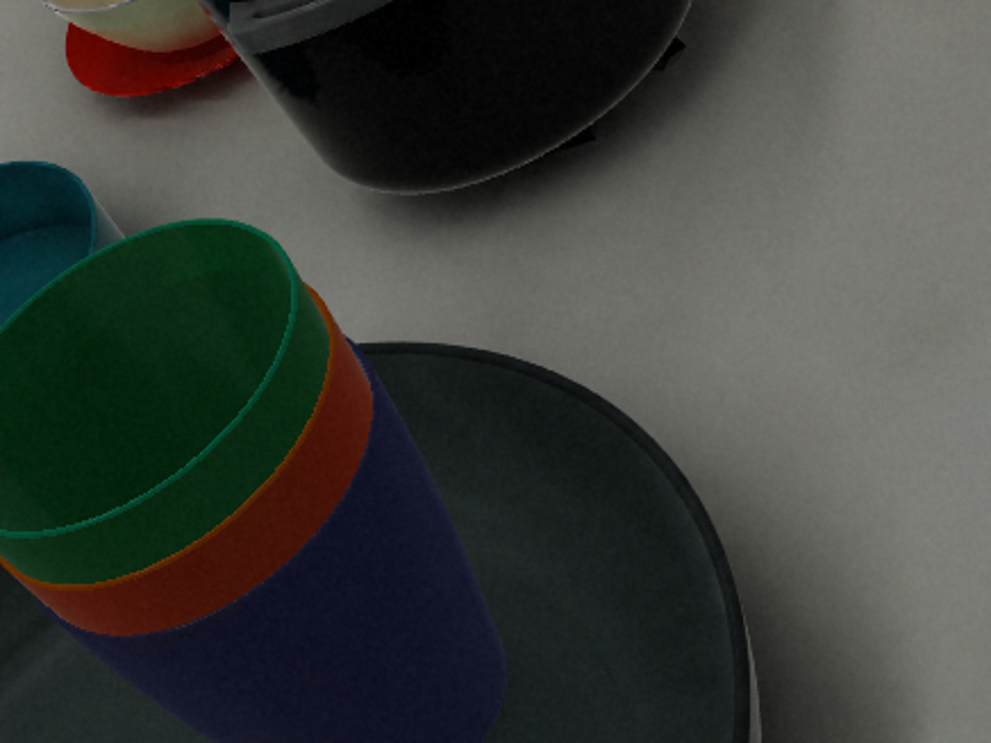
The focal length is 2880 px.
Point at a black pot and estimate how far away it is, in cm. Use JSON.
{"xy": [398, 94], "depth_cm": 66.8}
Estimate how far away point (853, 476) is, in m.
0.573
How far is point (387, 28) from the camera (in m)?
0.657
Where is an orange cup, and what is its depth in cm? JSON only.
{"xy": [278, 528], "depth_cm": 51.0}
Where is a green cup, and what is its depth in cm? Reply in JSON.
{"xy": [64, 405], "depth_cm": 57.0}
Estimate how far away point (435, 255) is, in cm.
69.8
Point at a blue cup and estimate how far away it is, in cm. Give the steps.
Position in the image: (357, 641)
Edges: (193, 729), (448, 513)
Span in pixels = sqrt((448 - 193)^2 + (729 - 513)^2) = 334 px
Real span: about 6.3 cm
Distance = focal length * real span / span in pixels = 2880 * 6.3 / 334 = 54.3 cm
